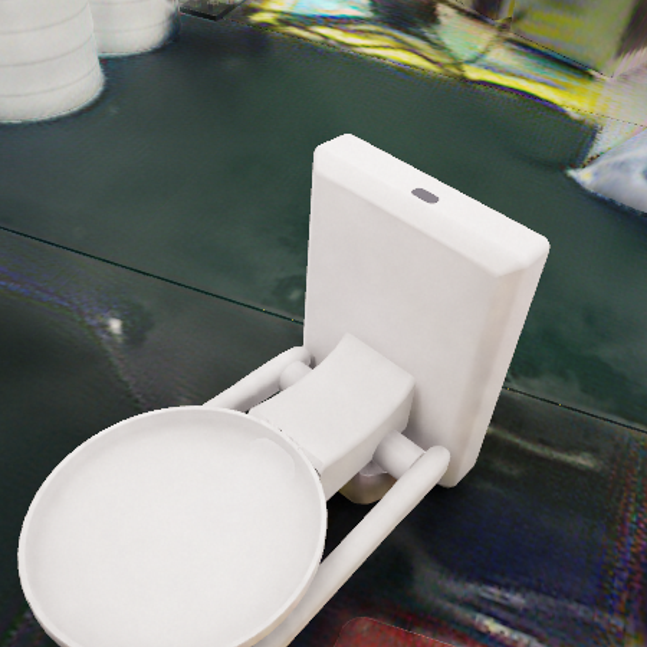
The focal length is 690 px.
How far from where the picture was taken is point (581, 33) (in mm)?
627

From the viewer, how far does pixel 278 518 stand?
10.09 inches

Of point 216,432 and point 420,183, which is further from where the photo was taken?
point 216,432

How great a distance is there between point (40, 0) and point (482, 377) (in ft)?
1.33

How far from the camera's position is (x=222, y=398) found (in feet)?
0.99

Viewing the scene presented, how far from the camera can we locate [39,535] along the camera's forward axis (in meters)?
0.24

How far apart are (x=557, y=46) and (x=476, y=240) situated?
0.52m

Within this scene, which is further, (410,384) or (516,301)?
(410,384)

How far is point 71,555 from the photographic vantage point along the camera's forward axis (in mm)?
243

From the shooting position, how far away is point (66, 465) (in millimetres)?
254

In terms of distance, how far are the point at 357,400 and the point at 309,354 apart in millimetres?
52

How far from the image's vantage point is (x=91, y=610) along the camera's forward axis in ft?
0.75

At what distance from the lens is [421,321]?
0.873 feet

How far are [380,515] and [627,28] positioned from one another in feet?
1.75

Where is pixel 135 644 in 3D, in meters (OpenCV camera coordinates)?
(-0.056, 0.099, 0.221)

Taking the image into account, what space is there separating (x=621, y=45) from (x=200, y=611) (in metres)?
0.60

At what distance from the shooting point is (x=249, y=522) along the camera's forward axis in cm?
25.8

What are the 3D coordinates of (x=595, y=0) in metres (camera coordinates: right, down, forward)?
(0.248, -0.293, 0.601)

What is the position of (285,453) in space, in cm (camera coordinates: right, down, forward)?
(-1.4, 5.0, 26.8)

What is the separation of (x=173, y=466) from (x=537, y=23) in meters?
0.58
